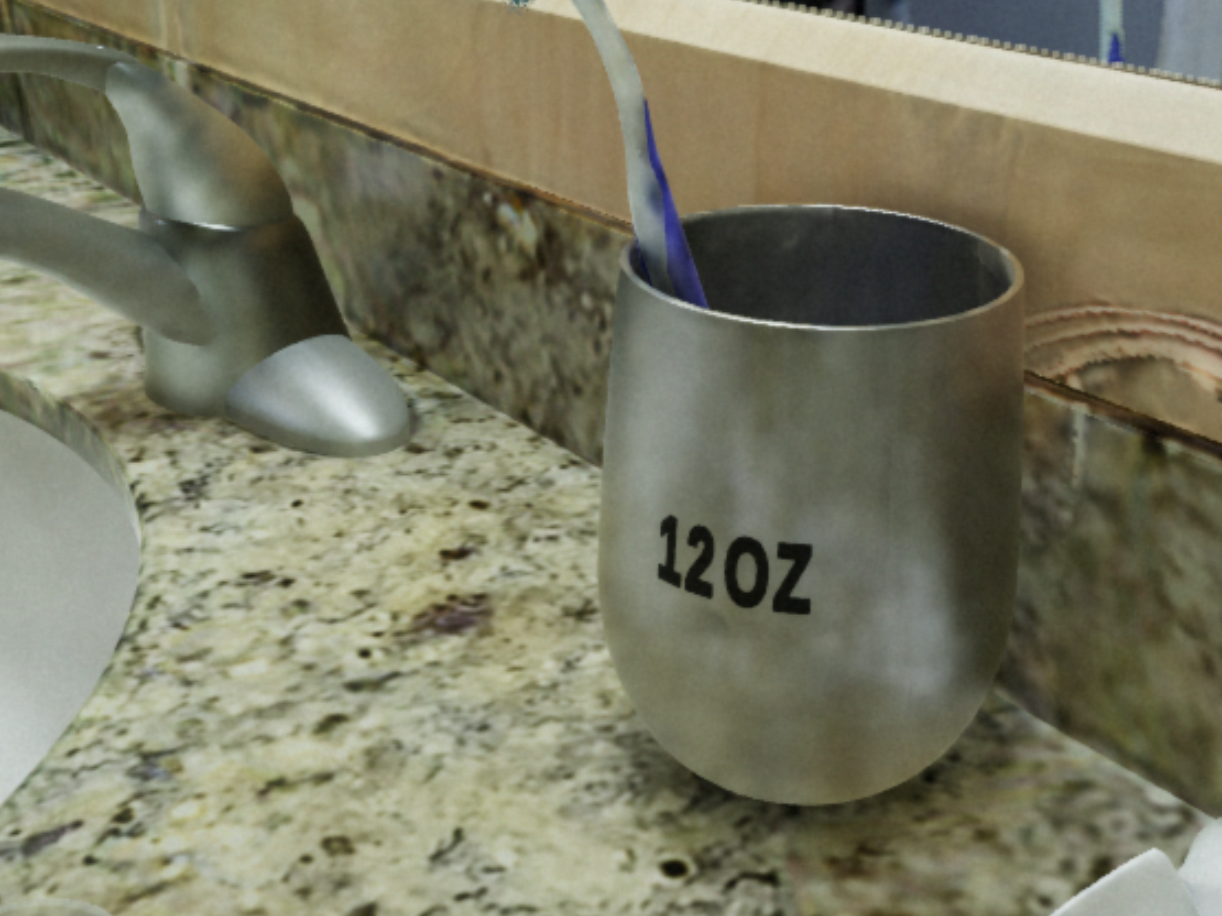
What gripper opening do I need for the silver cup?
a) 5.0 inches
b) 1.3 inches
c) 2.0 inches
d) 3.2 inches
d)
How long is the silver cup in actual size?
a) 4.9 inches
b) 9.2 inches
a)
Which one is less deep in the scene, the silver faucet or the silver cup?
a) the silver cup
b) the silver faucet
a)
